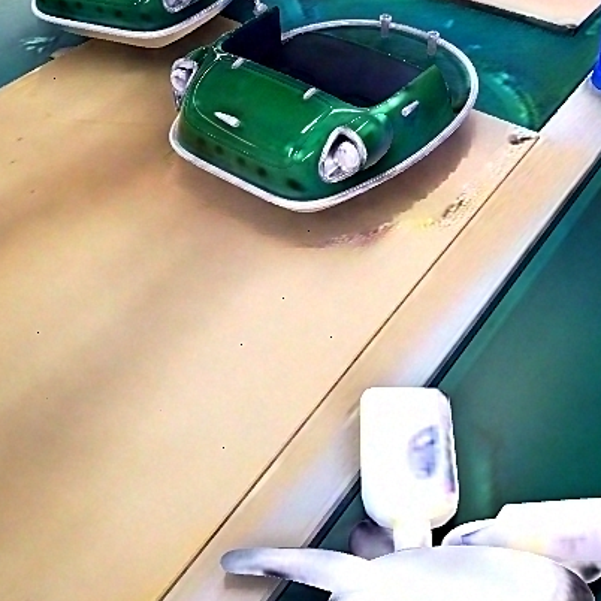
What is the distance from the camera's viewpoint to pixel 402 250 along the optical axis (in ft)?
1.31

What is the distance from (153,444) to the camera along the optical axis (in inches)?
12.66

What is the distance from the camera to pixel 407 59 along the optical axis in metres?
0.48

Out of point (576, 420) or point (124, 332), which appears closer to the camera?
point (576, 420)

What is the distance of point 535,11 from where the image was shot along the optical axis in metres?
0.57

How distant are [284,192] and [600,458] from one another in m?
0.19

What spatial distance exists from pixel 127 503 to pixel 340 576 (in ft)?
0.29

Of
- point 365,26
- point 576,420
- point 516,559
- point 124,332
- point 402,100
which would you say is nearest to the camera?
point 516,559

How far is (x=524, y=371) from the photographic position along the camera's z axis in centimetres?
35.7

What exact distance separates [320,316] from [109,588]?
0.15m

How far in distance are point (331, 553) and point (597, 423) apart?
0.444 ft

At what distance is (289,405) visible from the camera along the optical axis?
0.33 meters

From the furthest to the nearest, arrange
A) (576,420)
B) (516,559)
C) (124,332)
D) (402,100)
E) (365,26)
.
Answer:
(365,26) → (402,100) → (124,332) → (576,420) → (516,559)

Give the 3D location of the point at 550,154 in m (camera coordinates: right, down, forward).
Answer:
(0.145, -0.084, 0.459)

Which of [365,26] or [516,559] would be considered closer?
[516,559]

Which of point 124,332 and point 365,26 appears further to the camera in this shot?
point 365,26

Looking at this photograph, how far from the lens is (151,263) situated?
1.303 feet

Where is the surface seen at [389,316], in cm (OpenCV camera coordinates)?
(4.2, 0.7, 36.9)

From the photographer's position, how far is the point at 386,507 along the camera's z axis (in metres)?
0.29

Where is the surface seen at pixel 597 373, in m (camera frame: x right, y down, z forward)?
(0.135, 0.033, 0.355)

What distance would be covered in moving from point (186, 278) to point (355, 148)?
0.337ft

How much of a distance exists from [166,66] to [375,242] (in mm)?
217

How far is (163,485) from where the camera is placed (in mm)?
308
